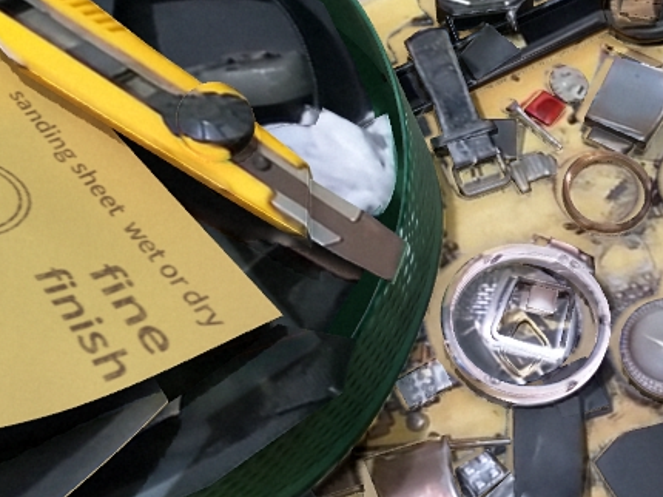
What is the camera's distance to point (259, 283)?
0.307m

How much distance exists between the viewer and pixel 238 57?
0.345m

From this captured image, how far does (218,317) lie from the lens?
266mm

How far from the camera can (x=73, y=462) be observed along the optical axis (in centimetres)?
23.7

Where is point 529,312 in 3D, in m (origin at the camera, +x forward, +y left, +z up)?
(0.325, -0.077, -0.025)

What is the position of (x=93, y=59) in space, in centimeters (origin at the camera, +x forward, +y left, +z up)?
(30.9, 8.2, 6.5)

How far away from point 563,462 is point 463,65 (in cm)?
17.7

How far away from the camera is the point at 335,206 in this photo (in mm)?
290

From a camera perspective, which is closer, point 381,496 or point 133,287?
point 133,287

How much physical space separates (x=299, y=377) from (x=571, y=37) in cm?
20.0

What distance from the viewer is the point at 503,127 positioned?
14.12 inches

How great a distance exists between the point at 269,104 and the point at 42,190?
3.66 inches

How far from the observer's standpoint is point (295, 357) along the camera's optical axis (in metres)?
0.275

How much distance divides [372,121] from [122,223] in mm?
101

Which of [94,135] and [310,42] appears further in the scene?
[310,42]

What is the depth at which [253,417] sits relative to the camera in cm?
26.6
